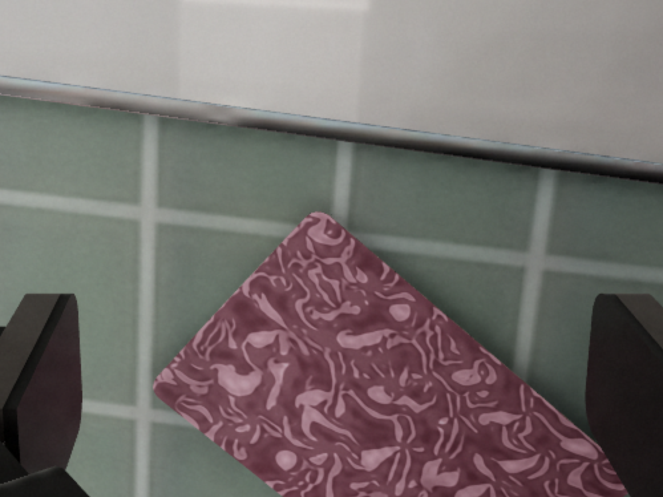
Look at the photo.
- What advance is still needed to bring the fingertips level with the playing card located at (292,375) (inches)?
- 2.0 inches
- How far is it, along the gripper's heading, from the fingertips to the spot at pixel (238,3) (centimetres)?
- 4.4 centimetres
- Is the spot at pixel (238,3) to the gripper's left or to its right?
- left
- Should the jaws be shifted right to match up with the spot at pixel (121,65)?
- no
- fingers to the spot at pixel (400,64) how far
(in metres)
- 0.056 metres
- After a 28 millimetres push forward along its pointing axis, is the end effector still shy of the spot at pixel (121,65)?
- yes
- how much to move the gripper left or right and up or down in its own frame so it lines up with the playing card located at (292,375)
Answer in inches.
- left 0.2 inches, down 1.2 inches
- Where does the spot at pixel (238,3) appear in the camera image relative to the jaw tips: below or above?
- above
